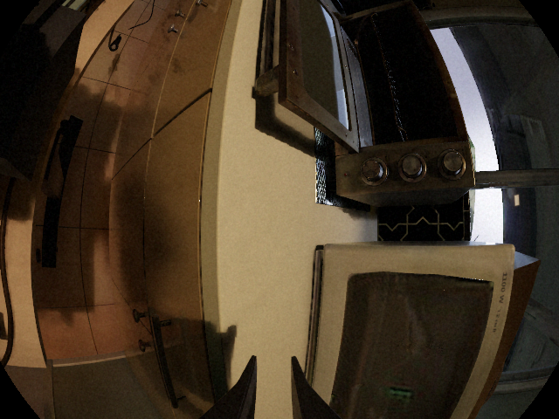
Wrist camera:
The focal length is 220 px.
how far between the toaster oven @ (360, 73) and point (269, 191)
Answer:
41.7 cm
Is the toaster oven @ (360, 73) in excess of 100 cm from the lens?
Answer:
no
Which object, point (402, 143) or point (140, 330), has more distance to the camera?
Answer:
point (140, 330)
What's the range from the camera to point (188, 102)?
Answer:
27.7 cm
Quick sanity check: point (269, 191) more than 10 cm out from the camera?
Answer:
yes
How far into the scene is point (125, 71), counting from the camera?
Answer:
79.1 cm
